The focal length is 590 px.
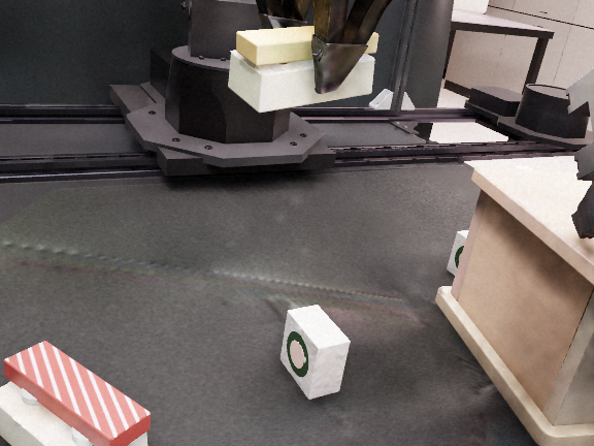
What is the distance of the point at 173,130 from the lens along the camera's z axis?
0.612 m

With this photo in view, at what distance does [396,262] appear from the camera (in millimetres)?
488

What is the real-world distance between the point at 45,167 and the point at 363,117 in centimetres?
49.1

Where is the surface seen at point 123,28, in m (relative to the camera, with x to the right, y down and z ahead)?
(-0.220, -0.247, 0.750)

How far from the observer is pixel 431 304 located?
436mm

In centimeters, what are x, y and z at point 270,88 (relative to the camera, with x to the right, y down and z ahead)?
(-1.3, -6.6, 28.8)

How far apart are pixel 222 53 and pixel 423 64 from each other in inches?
16.92

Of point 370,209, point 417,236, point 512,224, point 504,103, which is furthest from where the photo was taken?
point 504,103

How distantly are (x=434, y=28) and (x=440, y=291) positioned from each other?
0.610m

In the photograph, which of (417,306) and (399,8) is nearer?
(417,306)

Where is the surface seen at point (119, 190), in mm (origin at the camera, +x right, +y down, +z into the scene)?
(-164, -30, 544)

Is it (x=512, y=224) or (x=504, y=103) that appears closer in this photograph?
(x=512, y=224)

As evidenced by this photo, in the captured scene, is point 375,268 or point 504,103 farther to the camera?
point 504,103

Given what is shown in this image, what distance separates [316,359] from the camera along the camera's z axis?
0.313 metres

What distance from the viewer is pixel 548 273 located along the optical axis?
0.322 m

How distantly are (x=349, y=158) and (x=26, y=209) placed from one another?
14.08 inches

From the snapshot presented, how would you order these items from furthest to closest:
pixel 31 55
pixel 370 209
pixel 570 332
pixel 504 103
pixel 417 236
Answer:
pixel 504 103
pixel 31 55
pixel 370 209
pixel 417 236
pixel 570 332

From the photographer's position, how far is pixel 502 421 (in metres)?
0.331

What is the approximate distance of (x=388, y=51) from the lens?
881 mm

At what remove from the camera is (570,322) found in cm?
30.3

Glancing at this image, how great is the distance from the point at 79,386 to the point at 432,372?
207 mm

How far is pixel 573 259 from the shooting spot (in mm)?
291

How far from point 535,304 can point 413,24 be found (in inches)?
24.35
